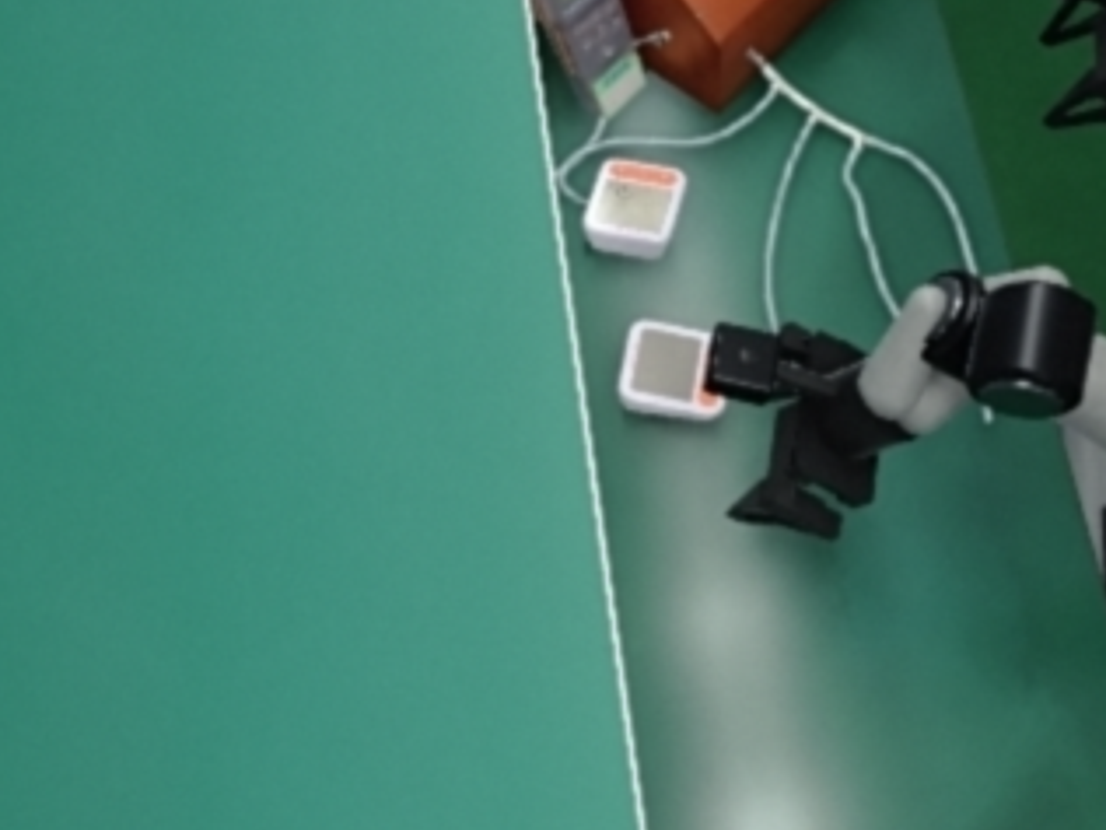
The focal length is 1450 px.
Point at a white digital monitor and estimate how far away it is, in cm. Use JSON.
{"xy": [614, 218], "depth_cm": 113.8}
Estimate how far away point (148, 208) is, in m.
0.503
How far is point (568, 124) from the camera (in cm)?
121.4
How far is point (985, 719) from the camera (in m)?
0.996
